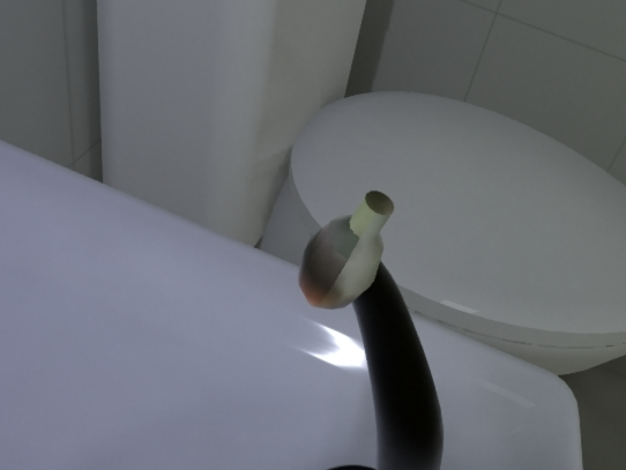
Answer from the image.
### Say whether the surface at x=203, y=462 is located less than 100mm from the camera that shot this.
nope

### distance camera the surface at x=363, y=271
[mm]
117

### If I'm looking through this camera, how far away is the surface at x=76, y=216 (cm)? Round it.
29

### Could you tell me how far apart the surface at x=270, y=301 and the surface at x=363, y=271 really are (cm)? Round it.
16

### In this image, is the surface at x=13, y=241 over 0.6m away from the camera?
nope

